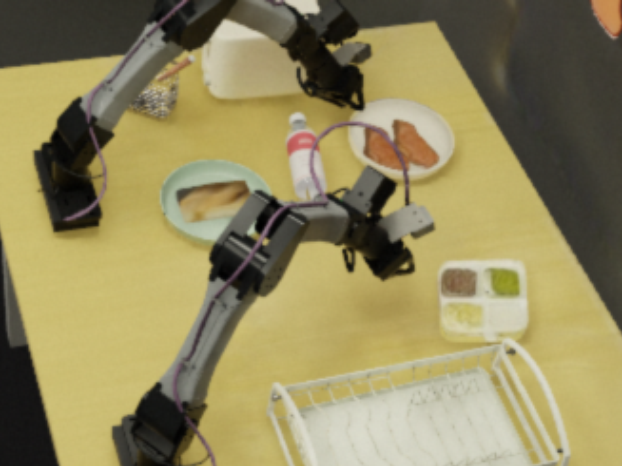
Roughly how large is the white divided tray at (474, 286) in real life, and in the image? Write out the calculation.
Physical span: about 16.2 cm
Edges: (437, 302), (526, 299)
Span in the image = sqrt((526 - 437)^2 + (302 - 299)^2) = 89 px
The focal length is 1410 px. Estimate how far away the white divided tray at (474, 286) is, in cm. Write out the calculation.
Depth = focal length * physical span / span in the image = 1410 * 16.2 / 89 = 256.7 cm
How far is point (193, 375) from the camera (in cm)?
201.7
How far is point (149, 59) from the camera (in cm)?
236.1
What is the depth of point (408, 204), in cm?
233.8
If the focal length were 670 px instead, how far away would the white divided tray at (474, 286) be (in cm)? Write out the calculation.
Depth = focal length * physical span / span in the image = 670 * 16.2 / 89 = 122.0 cm
